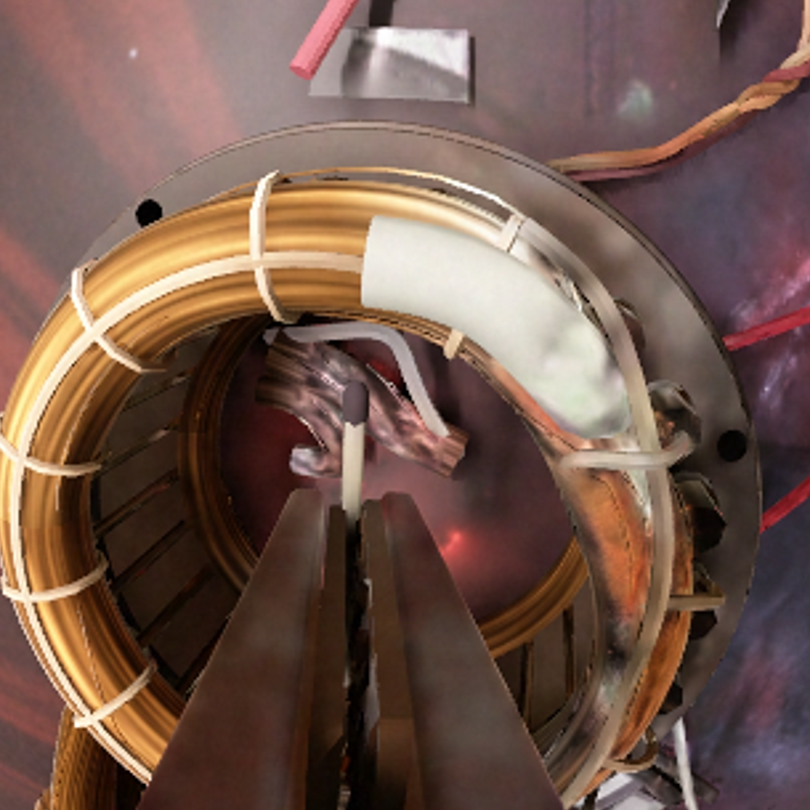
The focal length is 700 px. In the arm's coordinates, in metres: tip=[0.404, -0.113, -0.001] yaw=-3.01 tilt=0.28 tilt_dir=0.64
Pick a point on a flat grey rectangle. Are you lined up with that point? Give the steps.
Flat grey rectangle: at (434, 78)
Spot straight below the gripper: (414, 454)
Error right in the picture ~ 0.000 m
Error up in the picture ~ 0.071 m
Picture right, in the arm's axes = (cos(yaw), sin(yaw)) = (cos(-3.01), sin(-3.01)) = (-0.991, -0.131)
Picture up, in the arm's axes = (-sin(yaw), cos(yaw)) = (0.131, -0.991)
Move = error right * picture right + error up * picture up = 0.000 * (-0.991, -0.131) + 0.071 * (0.131, -0.991) = (0.009, -0.070) m
New position = tip + move = (0.404, -0.113) + (0.009, -0.070) = (0.413, -0.183) m
Distance to move = sqrt(0.009**2 + (-0.070)**2) = 0.071 m
Lined up (within 0.02 m)? 0.071 >= 0.02, so no
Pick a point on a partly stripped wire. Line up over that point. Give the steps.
Partly stripped wire: at (691, 144)
Spot straight below the gripper: (414, 454)
Error right in the picture ~ 0.046 m
Error up in the picture ~ 0.063 m
Picture right, in the arm's axes = (cos(yaw), sin(yaw)) = (cos(-3.01), sin(-3.01)) = (-0.991, -0.131)
Picture up, in the arm's axes = (-sin(yaw), cos(yaw)) = (0.131, -0.991)
Move = error right * picture right + error up * picture up = 0.046 * (-0.991, -0.131) + 0.063 * (0.131, -0.991) = (-0.037, -0.068) m
New position = tip + move = (0.404, -0.113) + (-0.037, -0.068) = (0.367, -0.181) m
Distance to move = sqrt((-0.037)**2 + (-0.068)**2) = 0.077 m
Lined up before moving (within 0.02 m)? 0.077 >= 0.02, so no
